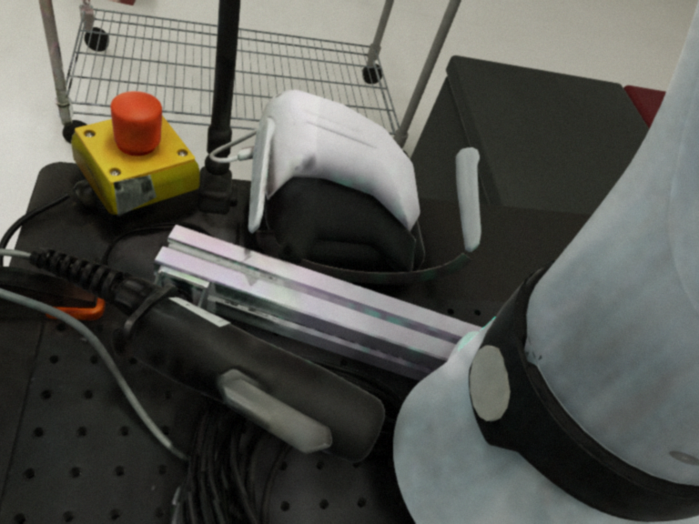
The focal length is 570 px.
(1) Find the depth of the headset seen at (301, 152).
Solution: roughly 432 millimetres
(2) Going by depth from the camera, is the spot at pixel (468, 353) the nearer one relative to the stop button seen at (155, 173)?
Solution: yes
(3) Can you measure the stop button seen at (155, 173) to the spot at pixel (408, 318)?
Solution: roughly 228 millimetres
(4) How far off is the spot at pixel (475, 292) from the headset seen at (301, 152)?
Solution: roughly 213 millimetres
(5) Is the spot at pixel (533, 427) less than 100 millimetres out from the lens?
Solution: no
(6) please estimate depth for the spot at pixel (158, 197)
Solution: roughly 459 millimetres
